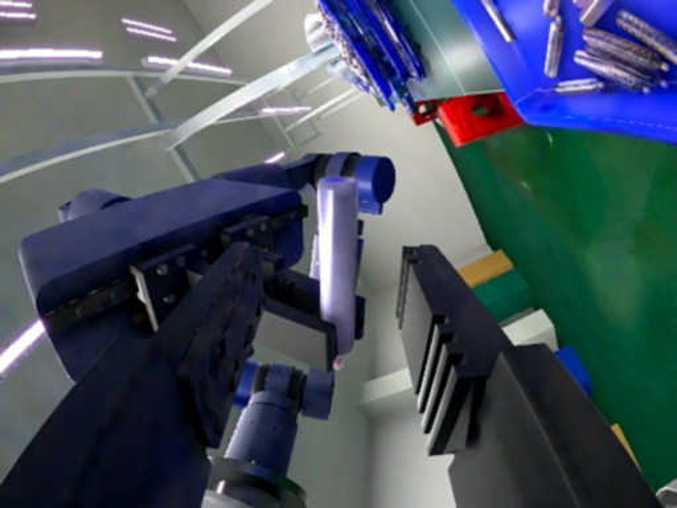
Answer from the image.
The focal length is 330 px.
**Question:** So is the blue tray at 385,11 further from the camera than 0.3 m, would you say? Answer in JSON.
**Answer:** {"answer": true}

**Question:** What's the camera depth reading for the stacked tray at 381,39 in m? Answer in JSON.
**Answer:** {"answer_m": 0.624}

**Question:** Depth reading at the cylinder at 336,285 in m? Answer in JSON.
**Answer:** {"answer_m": 0.092}

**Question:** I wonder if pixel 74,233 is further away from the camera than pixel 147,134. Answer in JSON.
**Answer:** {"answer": false}

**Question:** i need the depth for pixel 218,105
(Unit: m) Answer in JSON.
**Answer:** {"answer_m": 1.337}

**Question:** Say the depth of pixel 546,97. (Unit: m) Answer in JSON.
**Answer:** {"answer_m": 0.235}

